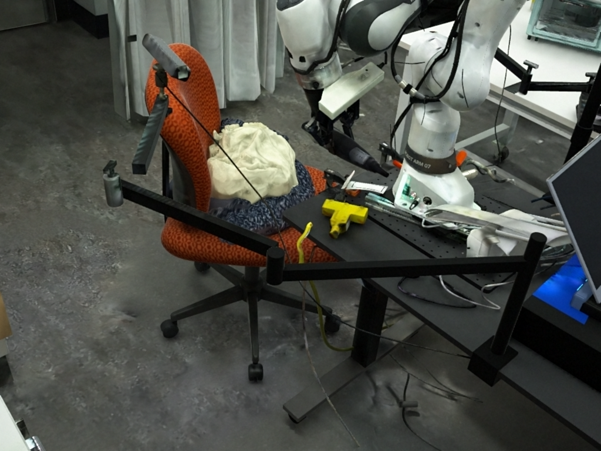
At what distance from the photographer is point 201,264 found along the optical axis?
2.508 meters

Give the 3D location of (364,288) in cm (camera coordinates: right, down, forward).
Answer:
(18.8, 18.4, 194.8)

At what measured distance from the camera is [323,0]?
1150mm

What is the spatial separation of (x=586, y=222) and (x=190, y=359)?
1.381m

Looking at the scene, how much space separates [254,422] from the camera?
2.019 metres

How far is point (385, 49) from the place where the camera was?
3.738 ft

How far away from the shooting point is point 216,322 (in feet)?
7.682

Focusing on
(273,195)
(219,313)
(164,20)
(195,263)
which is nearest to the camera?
(273,195)

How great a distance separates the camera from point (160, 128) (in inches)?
52.89

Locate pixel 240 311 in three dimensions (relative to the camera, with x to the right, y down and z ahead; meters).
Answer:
(-0.218, 0.311, 2.391)

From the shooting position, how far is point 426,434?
6.641ft

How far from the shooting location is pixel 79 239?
104.46 inches

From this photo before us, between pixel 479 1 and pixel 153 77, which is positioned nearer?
pixel 479 1

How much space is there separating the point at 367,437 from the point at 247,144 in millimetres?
960

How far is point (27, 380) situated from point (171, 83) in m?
1.074

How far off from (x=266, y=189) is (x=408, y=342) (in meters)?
0.812

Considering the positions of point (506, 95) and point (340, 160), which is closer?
point (506, 95)
